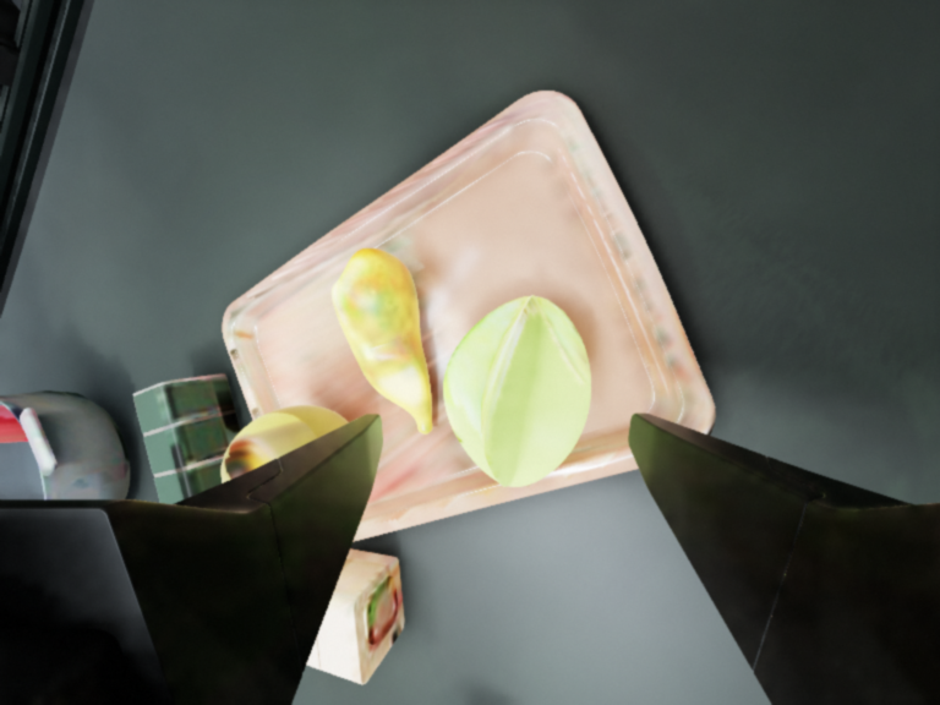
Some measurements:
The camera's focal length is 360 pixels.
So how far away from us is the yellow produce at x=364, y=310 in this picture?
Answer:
about 14.7 cm
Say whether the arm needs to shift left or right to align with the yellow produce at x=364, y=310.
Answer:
left
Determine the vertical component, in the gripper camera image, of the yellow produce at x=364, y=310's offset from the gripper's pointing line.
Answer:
up by 2.8 cm
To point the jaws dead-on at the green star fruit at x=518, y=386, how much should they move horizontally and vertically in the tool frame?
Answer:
right by 0.5 cm and up by 0.8 cm
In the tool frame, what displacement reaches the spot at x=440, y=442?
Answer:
left by 2.5 cm, down by 4.0 cm and forward by 6.0 cm
